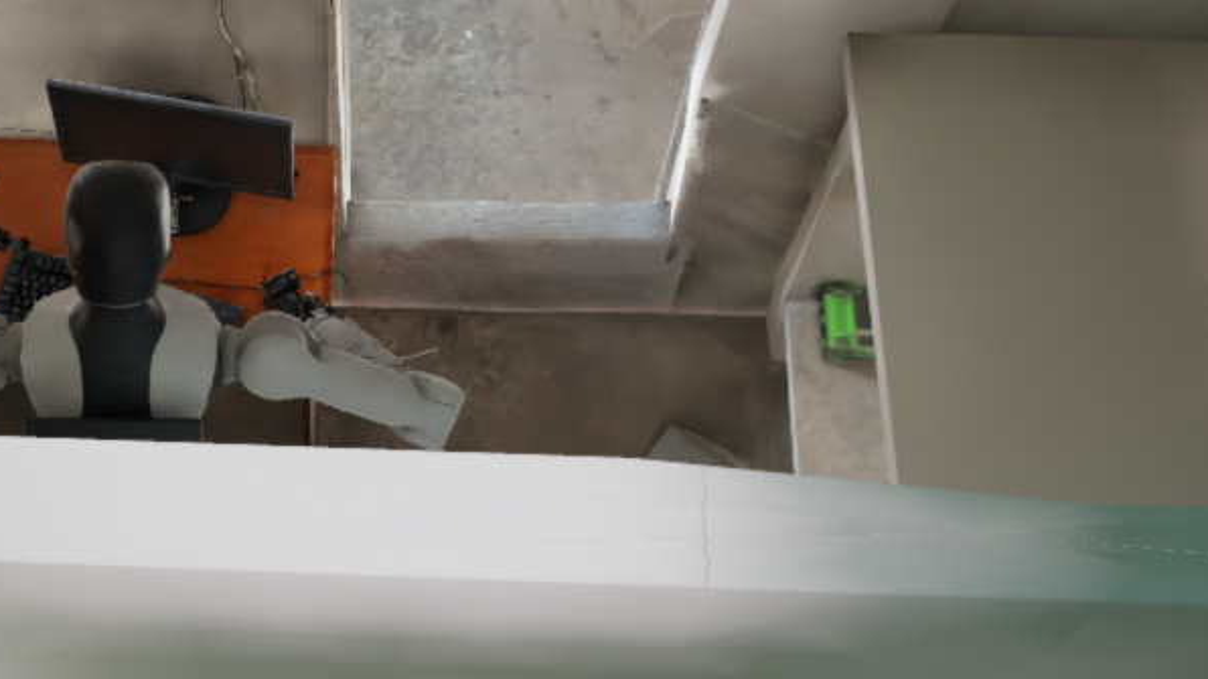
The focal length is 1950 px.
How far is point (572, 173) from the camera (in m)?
4.909
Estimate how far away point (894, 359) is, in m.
3.354
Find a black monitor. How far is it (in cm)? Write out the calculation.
Position in the image: (120, 126)
Opposite edges: (59, 147), (293, 187)
Size in pixels = sqrt((293 - 59)**2 + (187 - 147)**2) = 237 px
True size ~ 46.5 cm
Distance = focal length * true size / size in pixels = 1950 * 46.5 / 237 = 382.6 cm
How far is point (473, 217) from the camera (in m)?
4.393
